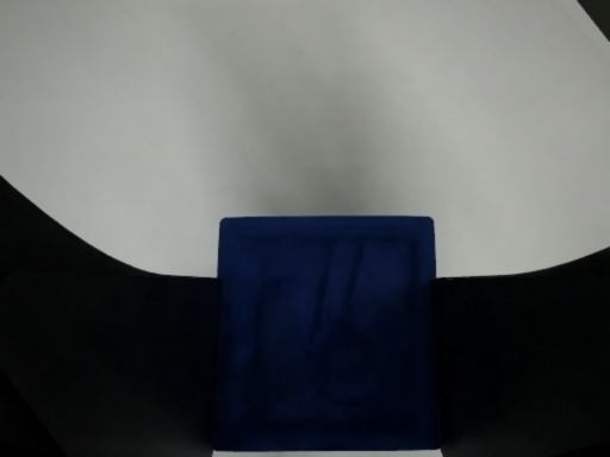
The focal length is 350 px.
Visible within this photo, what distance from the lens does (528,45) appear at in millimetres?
223

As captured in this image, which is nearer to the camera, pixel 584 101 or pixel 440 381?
pixel 440 381

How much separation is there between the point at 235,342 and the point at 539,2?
0.280 metres

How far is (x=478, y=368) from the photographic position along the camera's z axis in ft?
0.209

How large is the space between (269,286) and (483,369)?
4.7cm

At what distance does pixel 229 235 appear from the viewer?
0.086 m

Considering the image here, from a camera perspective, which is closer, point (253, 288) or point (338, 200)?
point (253, 288)

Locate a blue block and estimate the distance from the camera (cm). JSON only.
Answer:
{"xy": [363, 319], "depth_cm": 8.3}

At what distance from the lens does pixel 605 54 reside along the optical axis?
0.223 meters

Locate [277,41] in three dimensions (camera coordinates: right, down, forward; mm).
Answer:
(-18, -118, 223)

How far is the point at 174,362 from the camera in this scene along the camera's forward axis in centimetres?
5.8

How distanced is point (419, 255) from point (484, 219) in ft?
0.484

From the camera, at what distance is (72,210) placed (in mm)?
209

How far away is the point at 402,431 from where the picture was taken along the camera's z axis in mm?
80

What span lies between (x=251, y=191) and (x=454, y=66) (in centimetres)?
14.9

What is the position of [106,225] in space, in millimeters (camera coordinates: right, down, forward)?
(-117, -2, 208)

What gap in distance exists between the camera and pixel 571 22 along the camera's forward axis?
22.5cm
